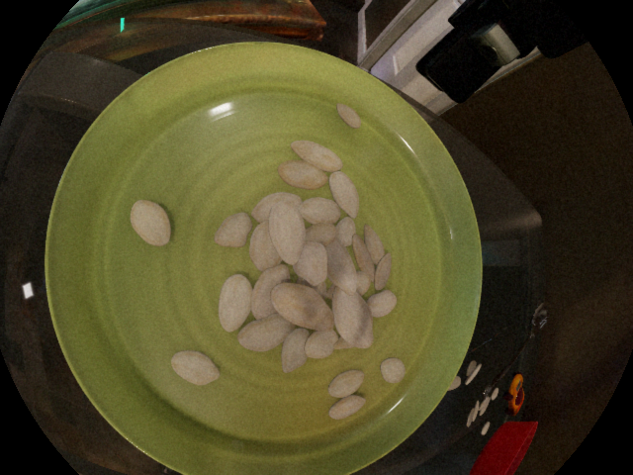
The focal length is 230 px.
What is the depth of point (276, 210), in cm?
7.9
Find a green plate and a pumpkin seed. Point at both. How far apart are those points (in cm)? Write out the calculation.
Green plate: at (120, 292), depth: about 5.6 cm
Pumpkin seed: at (240, 228), depth: about 7.4 cm
Difference across the image: about 4.6 cm
Depth difference = 7.4 - 5.6 = 1.8 cm
Distance = sqrt(difference across the image^2 + depth difference^2) = sqrt(4.6^2 + 1.8^2) = 4.9 cm
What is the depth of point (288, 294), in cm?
7.5
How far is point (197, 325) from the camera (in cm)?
6.6
